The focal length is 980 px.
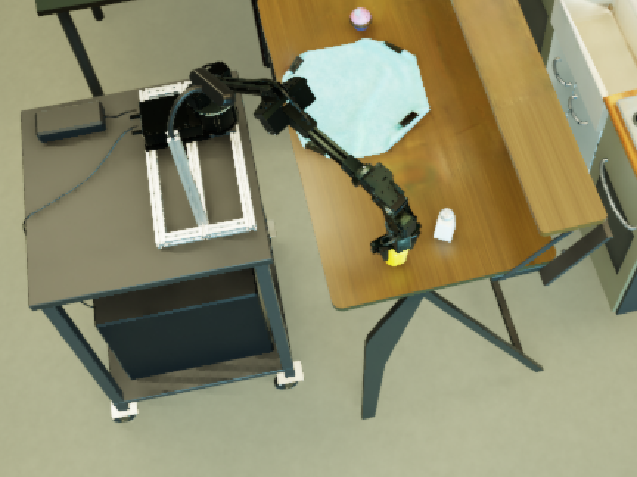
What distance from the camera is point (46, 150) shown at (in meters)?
2.030

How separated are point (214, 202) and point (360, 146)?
0.321m

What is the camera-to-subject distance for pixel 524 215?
1905 millimetres

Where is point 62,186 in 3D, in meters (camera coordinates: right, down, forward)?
(-0.518, -0.106, 1.985)

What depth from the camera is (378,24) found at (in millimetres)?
2161

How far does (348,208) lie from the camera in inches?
76.39

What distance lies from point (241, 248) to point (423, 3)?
0.728 meters

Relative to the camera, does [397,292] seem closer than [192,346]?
Yes

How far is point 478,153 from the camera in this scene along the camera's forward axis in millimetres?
1981

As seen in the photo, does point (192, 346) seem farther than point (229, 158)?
Yes

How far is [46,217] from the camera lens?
6.404ft

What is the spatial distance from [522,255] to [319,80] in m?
0.584

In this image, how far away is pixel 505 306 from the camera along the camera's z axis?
2469mm

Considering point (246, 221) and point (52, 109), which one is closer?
point (246, 221)

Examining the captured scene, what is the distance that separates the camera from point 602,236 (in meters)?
1.754

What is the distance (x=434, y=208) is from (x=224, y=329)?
23.99 inches

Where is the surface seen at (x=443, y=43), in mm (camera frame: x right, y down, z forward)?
(271, -425, 2123)
